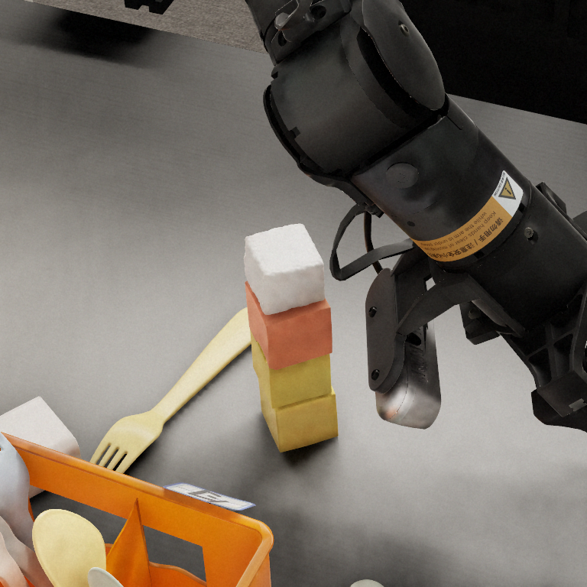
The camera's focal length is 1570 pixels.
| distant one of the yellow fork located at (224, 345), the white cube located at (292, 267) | yellow fork |
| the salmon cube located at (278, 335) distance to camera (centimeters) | 78 |
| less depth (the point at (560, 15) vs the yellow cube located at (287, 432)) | yellow cube located at (287, 432) |
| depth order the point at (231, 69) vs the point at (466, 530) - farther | point at (231, 69) |
